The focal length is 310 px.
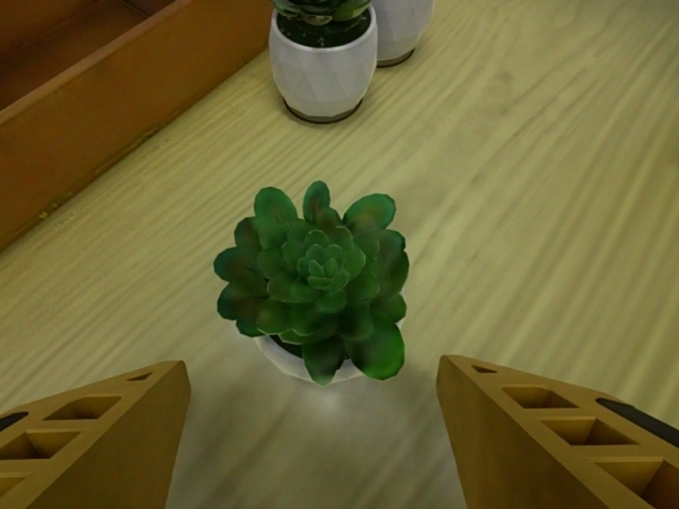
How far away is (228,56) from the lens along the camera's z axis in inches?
7.51

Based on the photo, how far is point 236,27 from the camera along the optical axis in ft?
0.602

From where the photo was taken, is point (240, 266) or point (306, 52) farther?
point (306, 52)

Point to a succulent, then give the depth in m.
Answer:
(299, 301), 0.080 m

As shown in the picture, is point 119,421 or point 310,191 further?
point 310,191

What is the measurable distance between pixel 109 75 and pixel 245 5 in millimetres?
91

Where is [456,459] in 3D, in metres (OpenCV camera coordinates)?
(0.030, 0.054, 0.085)

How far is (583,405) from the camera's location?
2.57 inches

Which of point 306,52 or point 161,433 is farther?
point 306,52

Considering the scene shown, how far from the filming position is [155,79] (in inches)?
6.34

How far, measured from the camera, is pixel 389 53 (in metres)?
0.201

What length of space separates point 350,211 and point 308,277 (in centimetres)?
3.2

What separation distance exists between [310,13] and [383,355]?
0.497 feet

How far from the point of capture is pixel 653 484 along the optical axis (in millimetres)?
52

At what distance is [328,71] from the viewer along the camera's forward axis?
6.10 inches

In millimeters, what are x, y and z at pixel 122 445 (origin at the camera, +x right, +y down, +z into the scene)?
(-42, 37, 57)

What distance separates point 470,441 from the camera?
7.7cm

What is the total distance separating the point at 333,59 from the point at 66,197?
0.161 m
